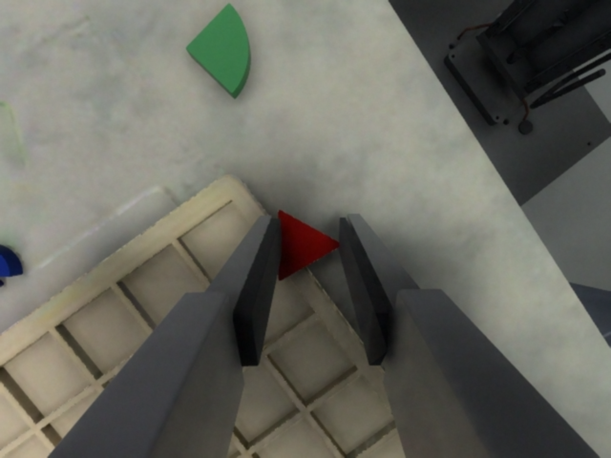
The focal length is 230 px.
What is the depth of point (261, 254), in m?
0.055
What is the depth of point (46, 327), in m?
0.090
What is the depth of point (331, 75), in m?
0.098
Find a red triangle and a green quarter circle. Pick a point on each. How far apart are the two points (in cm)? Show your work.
Red triangle: at (302, 246), depth ≈ 7.9 cm
Green quarter circle: at (232, 61), depth ≈ 9.1 cm
Difference in the image plane ≈ 7.6 cm
Depth difference = 9.1 − 7.9 = 1.2 cm
Total distance = √(difference in the image plane² + depth difference²) = √(7.6² + 1.2²) = 7.7 cm
